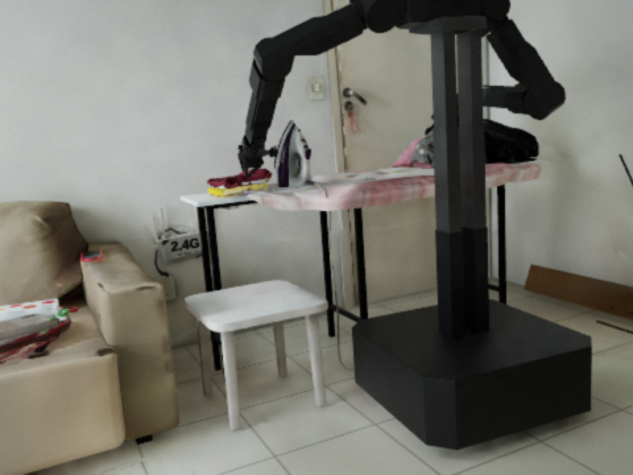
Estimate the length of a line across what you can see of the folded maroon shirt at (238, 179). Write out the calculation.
Actual size ≈ 24.2 cm
Edge pixels: (208, 185), (271, 174)
Apparent size = sqrt((271 - 208)^2 + (185 - 174)^2) = 64 px
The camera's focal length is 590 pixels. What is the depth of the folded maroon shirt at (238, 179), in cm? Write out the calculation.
Distance from the camera = focal length * actual size / apparent size = 590 * 24.2 / 64 = 223.1 cm
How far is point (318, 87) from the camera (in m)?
2.88
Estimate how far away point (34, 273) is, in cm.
210.4
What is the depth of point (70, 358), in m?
1.65
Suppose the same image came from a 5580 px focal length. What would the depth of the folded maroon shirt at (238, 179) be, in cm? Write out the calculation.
Distance from the camera = focal length * actual size / apparent size = 5580 * 24.2 / 64 = 2109.9 cm
